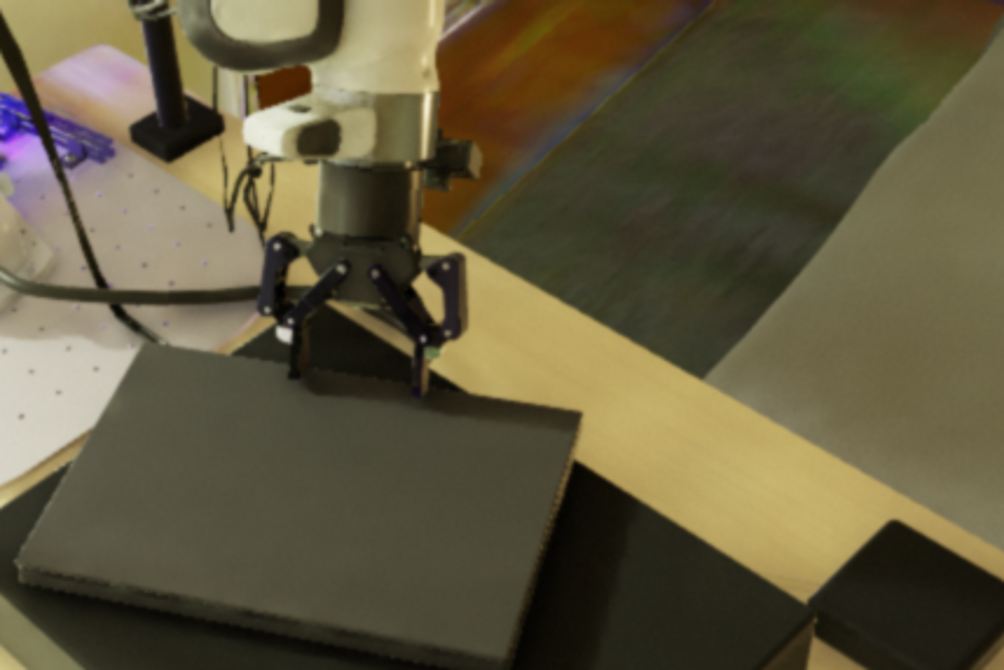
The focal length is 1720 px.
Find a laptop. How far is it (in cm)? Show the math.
Location: (352, 457)
Opposite edges: (77, 452), (547, 546)
Size in the image = √((547 - 77)² + (546 - 452)²) = 479 px
Real size ≈ 34.2 cm
Depth = focal length · real size / size in the image = 1720 · 34.2 / 479 = 122.8 cm
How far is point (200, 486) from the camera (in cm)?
119.3
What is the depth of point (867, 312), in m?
2.102
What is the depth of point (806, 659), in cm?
114.3
